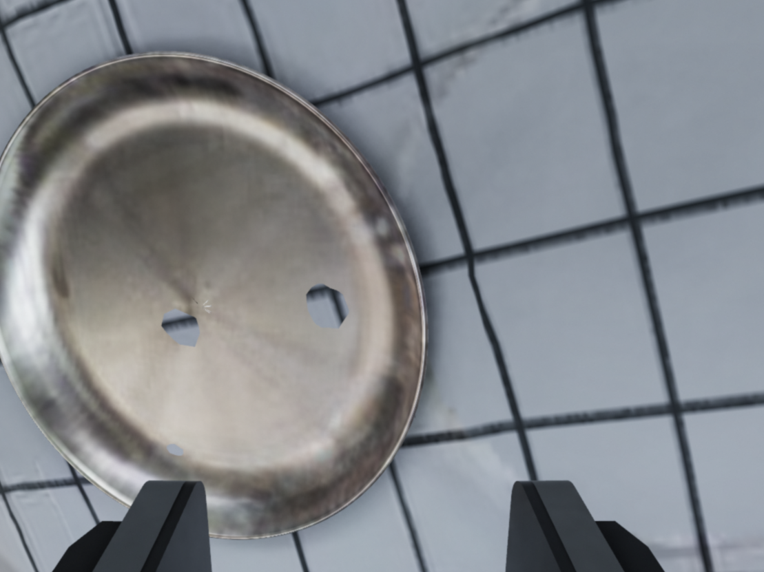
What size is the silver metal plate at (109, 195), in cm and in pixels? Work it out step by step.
Actual size ~ 14.0 cm
Opposite edges: (89, 66), (318, 523)
Size in pixels = sqrt((318 - 89)**2 + (523 - 66)**2) = 511 px
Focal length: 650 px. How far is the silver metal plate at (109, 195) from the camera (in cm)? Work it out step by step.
Depth = focal length * actual size / size in pixels = 650 * 14.0 / 511 = 17.8 cm
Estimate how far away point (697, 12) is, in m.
0.13
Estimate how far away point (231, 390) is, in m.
0.19
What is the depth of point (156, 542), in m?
0.07
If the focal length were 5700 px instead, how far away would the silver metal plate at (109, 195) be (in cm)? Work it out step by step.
Depth = focal length * actual size / size in pixels = 5700 * 14.0 / 511 = 156.2 cm
